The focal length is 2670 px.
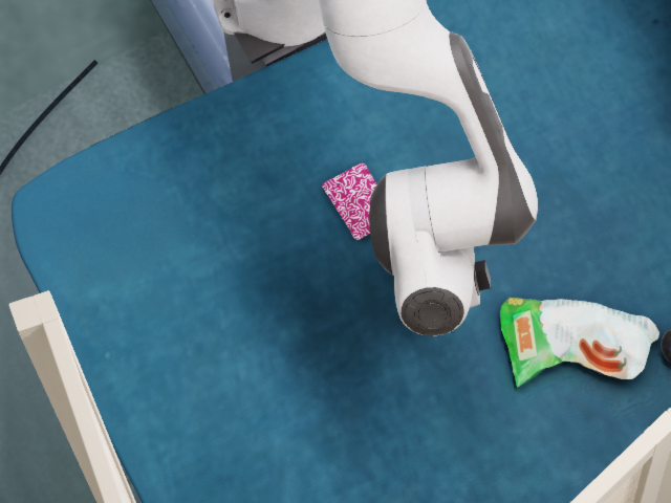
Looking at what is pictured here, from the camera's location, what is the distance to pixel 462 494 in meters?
3.20

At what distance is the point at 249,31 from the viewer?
3.40 metres

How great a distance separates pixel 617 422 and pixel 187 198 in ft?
1.98

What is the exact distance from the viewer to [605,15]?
11.181ft

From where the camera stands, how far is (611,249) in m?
3.30

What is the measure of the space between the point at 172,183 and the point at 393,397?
0.39m

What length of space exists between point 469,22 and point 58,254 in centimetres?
60.0

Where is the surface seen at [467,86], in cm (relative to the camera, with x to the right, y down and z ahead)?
(13.9, -17.4, 282.1)

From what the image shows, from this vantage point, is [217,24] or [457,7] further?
[217,24]

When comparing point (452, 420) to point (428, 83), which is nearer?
point (428, 83)

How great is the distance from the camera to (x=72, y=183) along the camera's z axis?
11.007 feet

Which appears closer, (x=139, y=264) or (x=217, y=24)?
(x=139, y=264)

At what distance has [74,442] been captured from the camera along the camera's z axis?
261.2cm

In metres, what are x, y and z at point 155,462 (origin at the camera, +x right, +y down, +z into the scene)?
(-0.217, 0.255, 3.226)

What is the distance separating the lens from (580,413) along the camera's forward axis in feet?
10.59

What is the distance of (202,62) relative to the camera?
3926mm

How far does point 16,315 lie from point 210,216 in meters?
1.06
